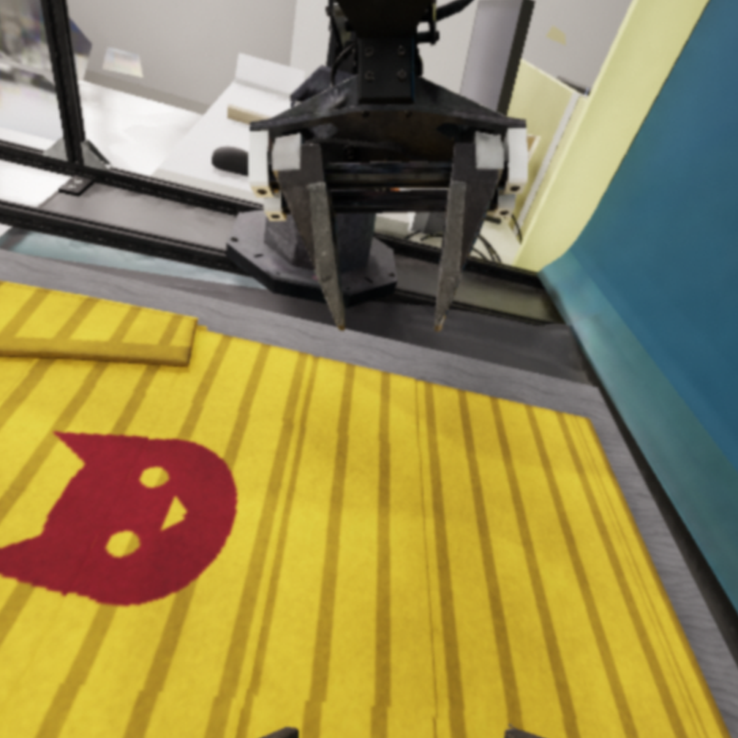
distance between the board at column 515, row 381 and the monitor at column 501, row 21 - 91.0 cm
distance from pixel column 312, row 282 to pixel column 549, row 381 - 28.9 cm
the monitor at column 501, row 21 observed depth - 101.1 cm
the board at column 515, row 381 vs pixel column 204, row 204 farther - pixel column 204, row 204
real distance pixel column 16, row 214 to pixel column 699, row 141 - 76.7 cm
